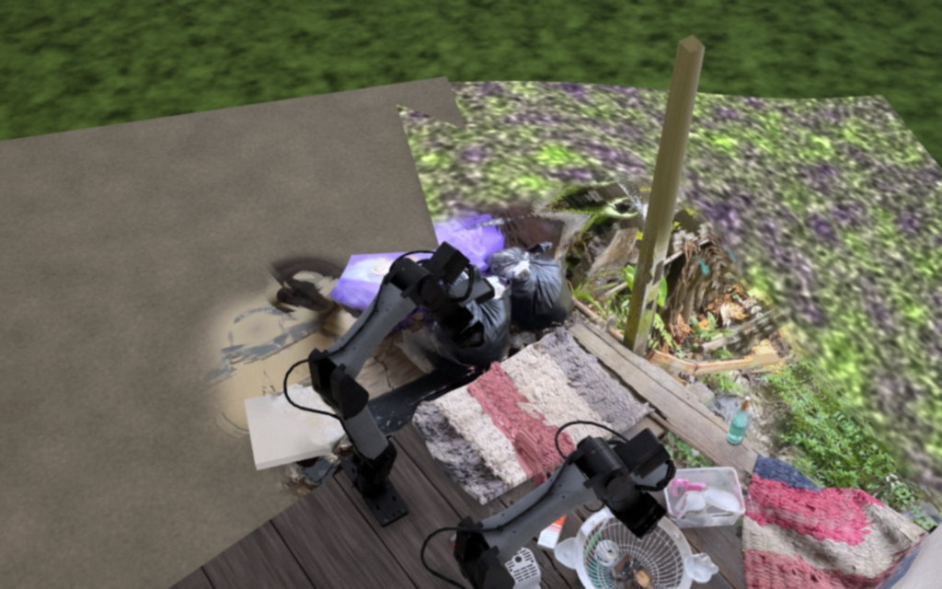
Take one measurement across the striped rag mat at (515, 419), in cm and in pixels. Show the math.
Real size ≈ 47.7 cm
Edges: (436, 463), (606, 370)
Apparent size = √((606 − 436)² + (463 − 370)²) = 194 px
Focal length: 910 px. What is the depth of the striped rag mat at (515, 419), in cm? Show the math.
Depth = focal length × real size ÷ apparent size = 910 × 47.7 ÷ 194 = 223.7 cm
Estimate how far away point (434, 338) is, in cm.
226.9
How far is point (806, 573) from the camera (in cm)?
183.3
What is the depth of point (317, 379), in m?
1.68
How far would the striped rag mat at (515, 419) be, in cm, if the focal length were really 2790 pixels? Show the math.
Depth = focal length × real size ÷ apparent size = 2790 × 47.7 ÷ 194 = 686.0 cm
